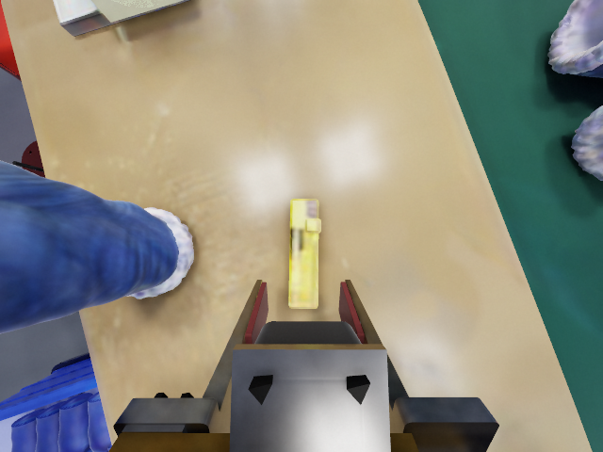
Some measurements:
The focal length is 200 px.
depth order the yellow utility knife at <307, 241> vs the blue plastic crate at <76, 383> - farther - The blue plastic crate
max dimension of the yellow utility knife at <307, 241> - 9 cm
